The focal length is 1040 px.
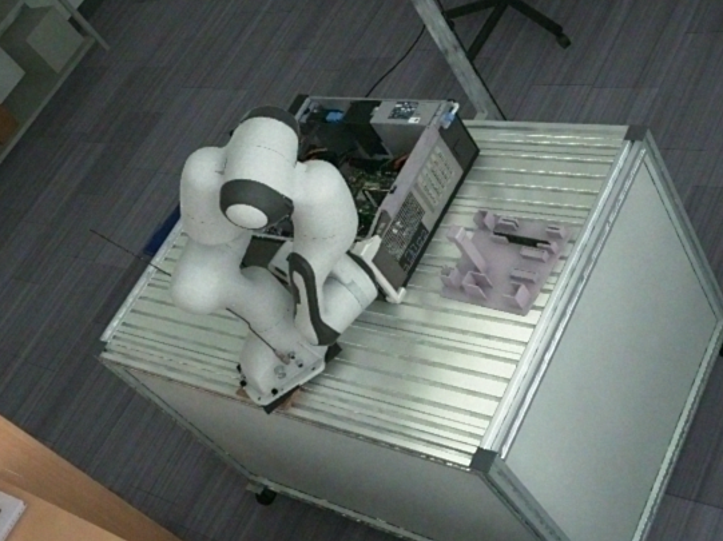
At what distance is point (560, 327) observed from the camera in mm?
1961

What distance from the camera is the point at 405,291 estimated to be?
2.168 meters

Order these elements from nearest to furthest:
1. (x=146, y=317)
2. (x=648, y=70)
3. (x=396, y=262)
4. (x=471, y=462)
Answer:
(x=471, y=462)
(x=396, y=262)
(x=146, y=317)
(x=648, y=70)

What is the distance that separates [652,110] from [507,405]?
1728 mm

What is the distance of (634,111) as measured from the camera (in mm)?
3336

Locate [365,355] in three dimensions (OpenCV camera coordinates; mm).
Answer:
(8, 174, 2124)

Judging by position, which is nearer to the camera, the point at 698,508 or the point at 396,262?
the point at 396,262

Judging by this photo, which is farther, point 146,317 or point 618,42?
point 618,42

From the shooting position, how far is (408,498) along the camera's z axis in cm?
235.0

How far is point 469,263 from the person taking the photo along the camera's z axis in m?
2.074

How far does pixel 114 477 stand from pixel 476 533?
5.427ft

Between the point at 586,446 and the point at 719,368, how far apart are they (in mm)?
693

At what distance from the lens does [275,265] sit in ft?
6.880

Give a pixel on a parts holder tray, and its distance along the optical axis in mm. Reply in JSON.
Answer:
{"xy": [513, 274], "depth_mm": 2030}

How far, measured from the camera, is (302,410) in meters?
2.119

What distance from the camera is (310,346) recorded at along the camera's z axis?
6.952ft

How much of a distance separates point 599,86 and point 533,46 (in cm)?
40.7

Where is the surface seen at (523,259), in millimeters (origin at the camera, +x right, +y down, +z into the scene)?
(320, -21, 2061)
